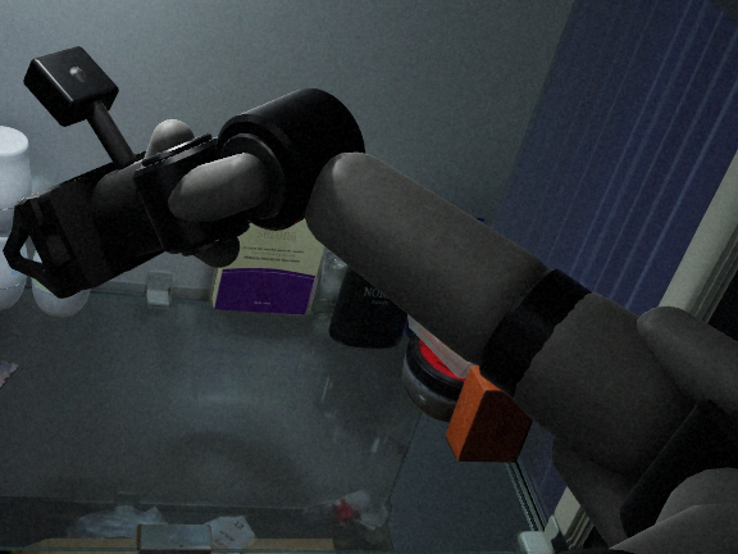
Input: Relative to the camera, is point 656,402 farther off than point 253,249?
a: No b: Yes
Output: a
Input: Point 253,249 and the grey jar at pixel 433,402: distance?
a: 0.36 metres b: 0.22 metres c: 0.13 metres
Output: b
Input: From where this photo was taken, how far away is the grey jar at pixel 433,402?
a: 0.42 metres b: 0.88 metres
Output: b
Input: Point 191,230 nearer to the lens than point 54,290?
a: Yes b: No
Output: a
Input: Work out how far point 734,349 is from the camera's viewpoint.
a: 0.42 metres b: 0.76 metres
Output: a
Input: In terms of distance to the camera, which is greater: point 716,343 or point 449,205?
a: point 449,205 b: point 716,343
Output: a
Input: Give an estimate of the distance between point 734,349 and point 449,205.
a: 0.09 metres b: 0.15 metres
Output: b
